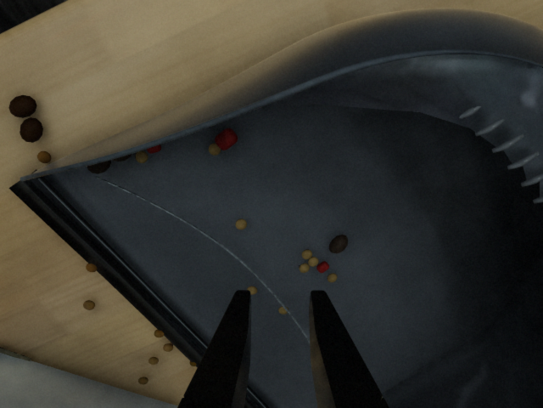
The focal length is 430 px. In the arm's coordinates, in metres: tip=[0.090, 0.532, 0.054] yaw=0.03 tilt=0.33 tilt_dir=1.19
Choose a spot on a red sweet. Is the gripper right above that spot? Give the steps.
Red sweet: at (232, 137)
Going straight down, the gripper lands at: (254, 192)
Error right in the image ≈ -0.008 m
Error up in the image ≈ 0.026 m
Image right, in the arm's axes = (cos(yaw), sin(yaw)) = (cos(0.03), sin(0.03)) = (1.000, 0.030)
Image up, in the arm's axes = (-sin(yaw), cos(yaw)) = (-0.030, 1.000)
Move = error right * image right + error up * image up = -0.008 * (1.000, 0.030) + 0.026 * (-0.030, 1.000) = (-0.009, 0.026) m
Target = tip + move = (0.090, 0.532) + (-0.009, 0.026) = (0.081, 0.558) m
Distance to move = sqrt((-0.009)^2 + 0.026^2) = 0.028 m
Lined up (within 0.02 m)? 0.028 >= 0.02, so no
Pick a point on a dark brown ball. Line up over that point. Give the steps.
Dark brown ball: at (35, 126)
Going straight down, the gripper lands at: (254, 192)
Error right in the image ≈ -0.085 m
Error up in the image ≈ 0.033 m
Image right, in the arm's axes = (cos(yaw), sin(yaw)) = (cos(0.03), sin(0.03)) = (1.000, 0.030)
Image up, in the arm's axes = (-sin(yaw), cos(yaw)) = (-0.030, 1.000)
Move = error right * image right + error up * image up = -0.085 * (1.000, 0.030) + 0.033 * (-0.030, 1.000) = (-0.086, 0.030) m
Target = tip + move = (0.090, 0.532) + (-0.086, 0.030) = (0.004, 0.562) m
Distance to move = sqrt((-0.086)^2 + 0.030^2) = 0.091 m
Lined up already (within 0.02 m)? 0.091 >= 0.02, so no
